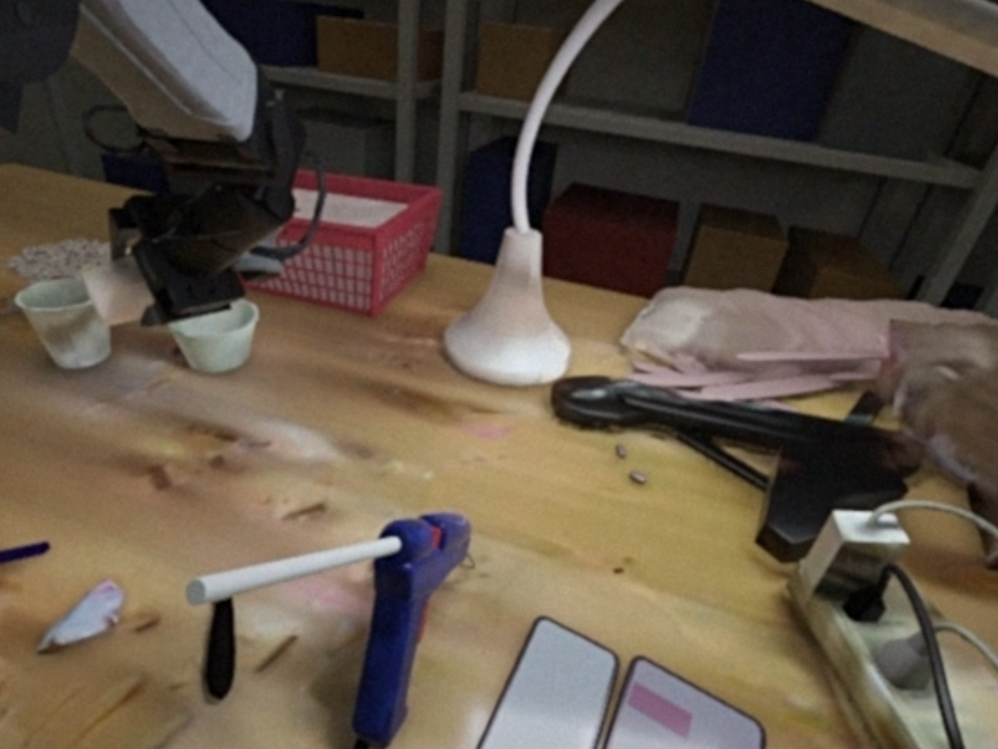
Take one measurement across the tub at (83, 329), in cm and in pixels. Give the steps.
Physical size ≈ 9.4 cm
Edge pixels: (43, 281), (92, 364)
Size in the image = √((92 − 43)² + (364 − 281)²) = 96 px
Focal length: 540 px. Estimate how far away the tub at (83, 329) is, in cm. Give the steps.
Depth = focal length × physical size / size in the image = 540 × 9.4 / 96 = 52.9 cm
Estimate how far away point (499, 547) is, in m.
0.406
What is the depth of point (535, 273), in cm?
58.7
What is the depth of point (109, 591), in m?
0.336
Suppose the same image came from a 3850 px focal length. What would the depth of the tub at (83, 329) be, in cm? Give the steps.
Depth = focal length × physical size / size in the image = 3850 × 9.4 / 96 = 377.0 cm
